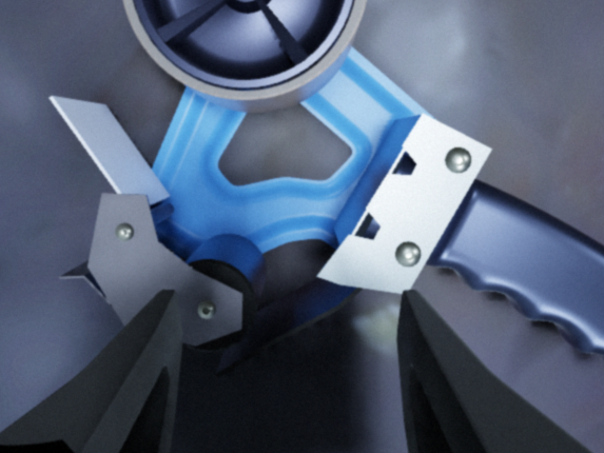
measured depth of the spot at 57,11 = 10.3 in.
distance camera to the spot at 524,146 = 10.6 in.
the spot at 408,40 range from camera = 10.4 in.
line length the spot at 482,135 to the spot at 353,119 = 2.2 in.
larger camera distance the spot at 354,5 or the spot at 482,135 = The spot at 482,135.
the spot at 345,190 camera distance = 10.6 in.
